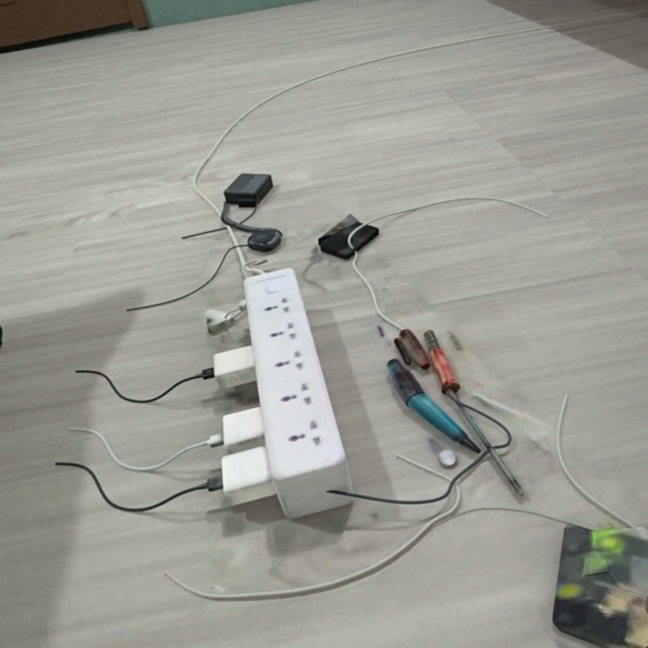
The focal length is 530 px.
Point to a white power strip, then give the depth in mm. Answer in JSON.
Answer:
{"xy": [281, 345], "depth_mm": 607}

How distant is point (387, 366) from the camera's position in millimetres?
642

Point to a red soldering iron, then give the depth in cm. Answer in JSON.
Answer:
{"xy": [446, 377], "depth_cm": 61.3}

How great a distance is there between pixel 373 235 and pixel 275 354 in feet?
1.21

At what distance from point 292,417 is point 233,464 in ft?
0.24

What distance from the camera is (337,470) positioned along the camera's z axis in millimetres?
481

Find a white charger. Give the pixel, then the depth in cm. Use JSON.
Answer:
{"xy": [240, 359], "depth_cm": 63.3}

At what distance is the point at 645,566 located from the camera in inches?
17.40

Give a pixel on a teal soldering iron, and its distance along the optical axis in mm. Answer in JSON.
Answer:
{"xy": [421, 402], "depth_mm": 584}

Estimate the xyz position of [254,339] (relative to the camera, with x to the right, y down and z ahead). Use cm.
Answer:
(-8.1, 1.8, 62.2)

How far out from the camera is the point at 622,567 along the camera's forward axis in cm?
44.3

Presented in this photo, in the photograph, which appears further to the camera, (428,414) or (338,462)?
(428,414)

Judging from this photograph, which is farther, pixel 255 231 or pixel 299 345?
pixel 255 231

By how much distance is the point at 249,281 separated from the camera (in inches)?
28.09

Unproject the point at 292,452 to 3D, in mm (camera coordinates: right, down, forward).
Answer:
(-29, 119, 492)

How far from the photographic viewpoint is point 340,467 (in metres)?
0.48

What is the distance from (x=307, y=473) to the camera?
18.73 inches

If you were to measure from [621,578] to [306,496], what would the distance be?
0.27 m

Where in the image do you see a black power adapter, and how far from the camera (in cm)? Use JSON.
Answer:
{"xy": [248, 195], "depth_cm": 102.2}

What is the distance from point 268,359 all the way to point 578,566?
35.4cm

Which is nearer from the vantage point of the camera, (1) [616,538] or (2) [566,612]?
(2) [566,612]

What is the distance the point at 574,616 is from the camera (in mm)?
421
